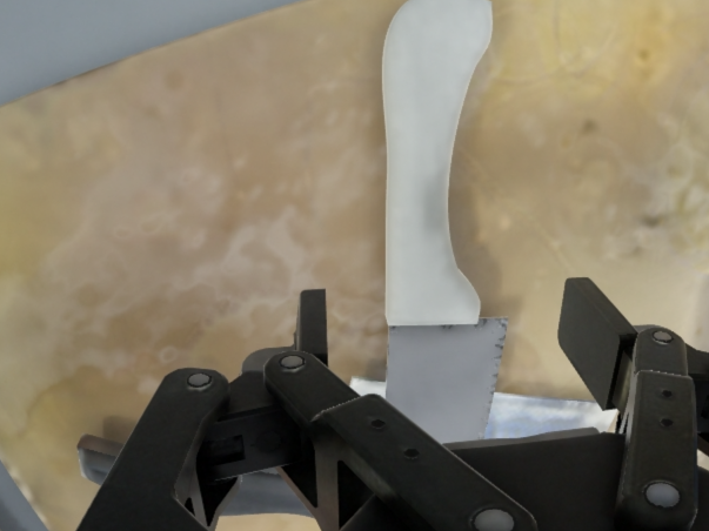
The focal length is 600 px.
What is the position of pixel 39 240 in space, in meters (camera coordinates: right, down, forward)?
(-0.134, -0.009, 0.229)

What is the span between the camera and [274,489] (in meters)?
0.256

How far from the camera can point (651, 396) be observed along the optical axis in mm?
94

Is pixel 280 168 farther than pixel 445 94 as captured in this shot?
Yes

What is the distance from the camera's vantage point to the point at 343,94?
0.223m

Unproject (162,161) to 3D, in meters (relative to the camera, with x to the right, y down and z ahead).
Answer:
(-0.075, -0.041, 0.224)

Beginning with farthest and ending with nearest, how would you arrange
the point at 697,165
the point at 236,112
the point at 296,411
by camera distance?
the point at 697,165 → the point at 236,112 → the point at 296,411

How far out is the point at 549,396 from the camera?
0.281 meters

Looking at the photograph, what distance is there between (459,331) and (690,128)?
139mm

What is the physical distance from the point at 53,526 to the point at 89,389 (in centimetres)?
10.7

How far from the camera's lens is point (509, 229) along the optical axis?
0.816ft

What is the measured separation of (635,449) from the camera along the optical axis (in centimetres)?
8.2

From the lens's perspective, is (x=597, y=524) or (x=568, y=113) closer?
(x=597, y=524)

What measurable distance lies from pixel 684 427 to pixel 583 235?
0.178 m

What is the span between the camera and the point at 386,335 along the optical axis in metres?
0.262

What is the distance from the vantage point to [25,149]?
0.214 meters

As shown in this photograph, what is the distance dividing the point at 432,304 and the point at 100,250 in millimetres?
138
